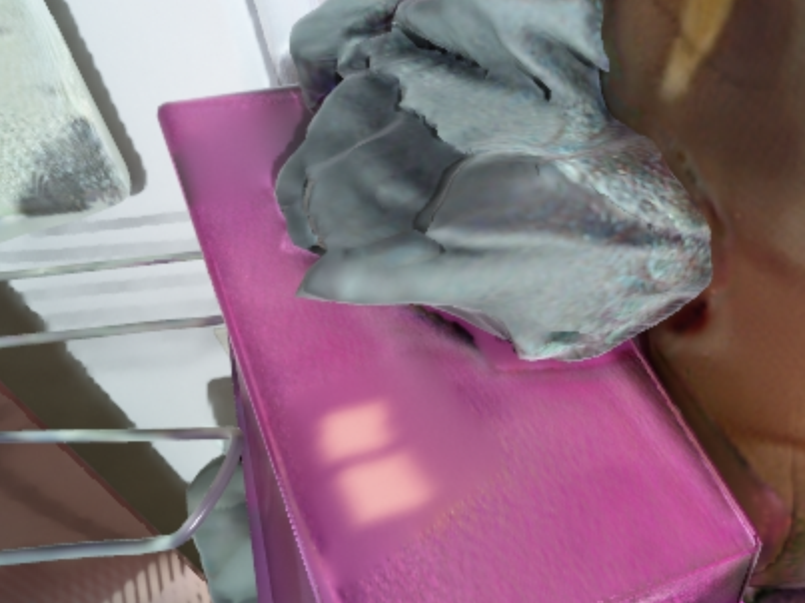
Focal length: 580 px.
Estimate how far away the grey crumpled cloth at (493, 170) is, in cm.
17.1
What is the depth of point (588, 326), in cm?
17.7
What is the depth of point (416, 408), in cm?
17.7
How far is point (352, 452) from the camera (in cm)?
16.6
